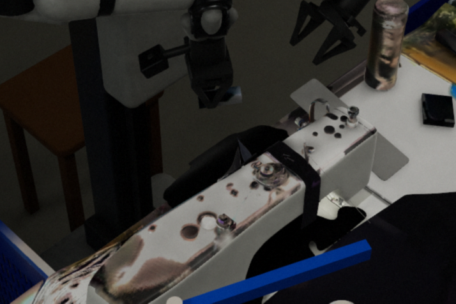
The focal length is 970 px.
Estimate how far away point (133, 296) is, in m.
1.364
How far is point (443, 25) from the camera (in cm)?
211.2
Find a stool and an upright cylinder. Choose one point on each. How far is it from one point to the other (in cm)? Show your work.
Stool: pixel (57, 111), depth ≈ 234.1 cm
Upright cylinder: pixel (381, 58), depth ≈ 189.2 cm
Difference across the image ≈ 71.2 cm
Depth difference = 234.1 - 189.2 = 44.9 cm
Total distance = √(difference across the image² + depth difference²) = √(71.2² + 44.9²) = 84.2 cm
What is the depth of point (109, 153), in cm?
208.0
